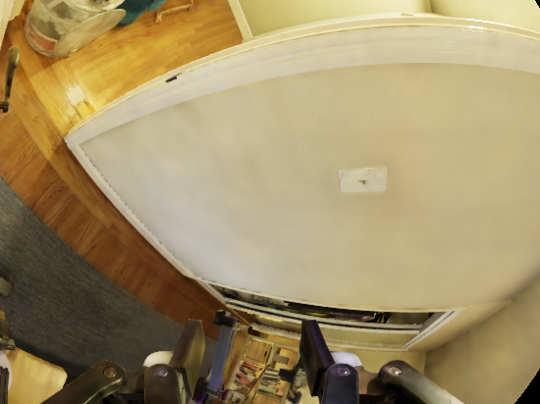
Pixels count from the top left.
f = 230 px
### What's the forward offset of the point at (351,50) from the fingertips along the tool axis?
~248 millimetres

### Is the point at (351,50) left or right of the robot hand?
right

